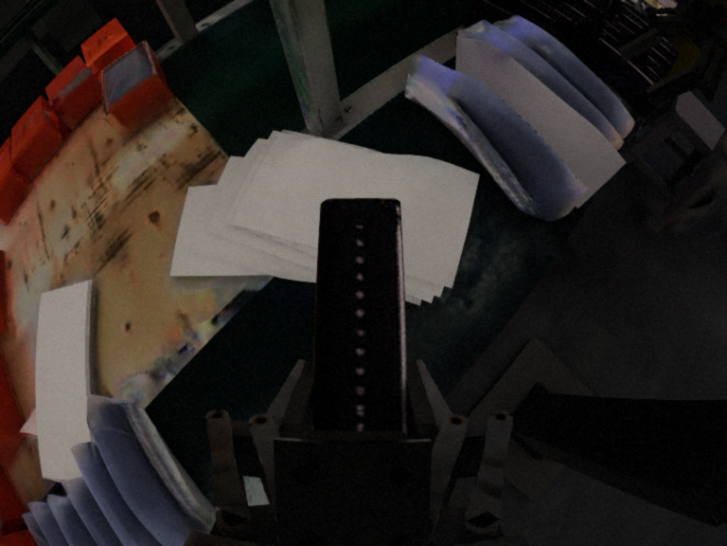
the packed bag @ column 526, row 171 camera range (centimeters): 30
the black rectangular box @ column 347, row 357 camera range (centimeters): 17
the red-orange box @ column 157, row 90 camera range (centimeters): 41
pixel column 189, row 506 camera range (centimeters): 25
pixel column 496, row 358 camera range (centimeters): 105
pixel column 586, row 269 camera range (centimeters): 111
